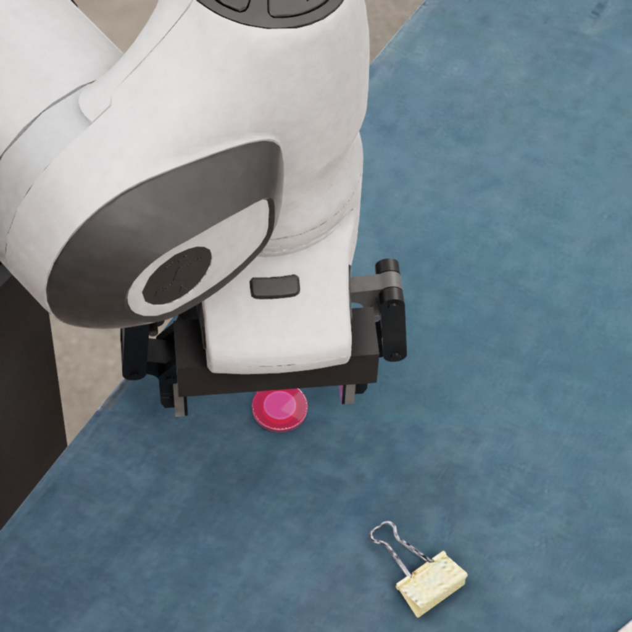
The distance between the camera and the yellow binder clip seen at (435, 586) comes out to 42.0 inches.
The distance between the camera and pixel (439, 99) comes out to 49.4 inches.
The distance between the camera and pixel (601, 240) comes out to 47.4 inches.
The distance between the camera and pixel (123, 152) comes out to 31.0 inches.
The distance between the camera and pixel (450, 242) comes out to 47.2 inches.
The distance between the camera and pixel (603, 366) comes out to 45.5 inches.
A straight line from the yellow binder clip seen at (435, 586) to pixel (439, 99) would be 13.0 inches long.
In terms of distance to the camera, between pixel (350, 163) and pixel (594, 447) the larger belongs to pixel (594, 447).
